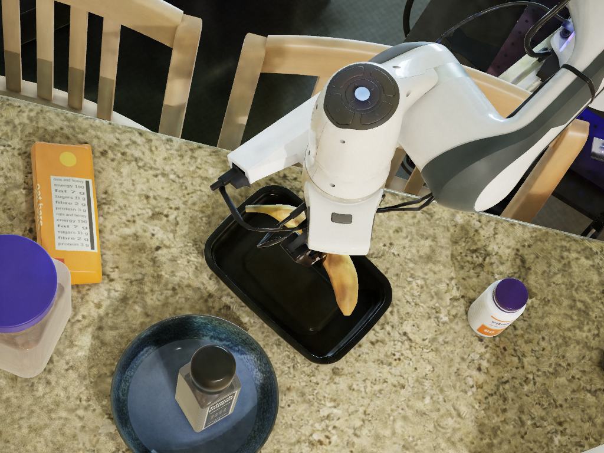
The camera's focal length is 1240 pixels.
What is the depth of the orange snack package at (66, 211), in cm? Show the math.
Actual size ≈ 7.5 cm
Opposite edges: (34, 214), (97, 210)
Size in the image = sqrt((97 - 34)^2 + (214 - 210)^2) = 63 px
Depth = focal length * actual size / size in the image = 1240 * 7.5 / 63 = 147.6 cm
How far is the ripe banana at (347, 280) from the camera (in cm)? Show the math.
Actual size ≈ 3.1 cm
Opposite edges: (332, 286), (357, 277)
Size in the image = sqrt((357 - 332)^2 + (286 - 277)^2) = 27 px
Depth = focal length * actual size / size in the image = 1240 * 3.1 / 27 = 142.4 cm
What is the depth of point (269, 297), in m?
1.522
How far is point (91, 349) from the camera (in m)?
1.464
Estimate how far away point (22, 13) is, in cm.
261.8
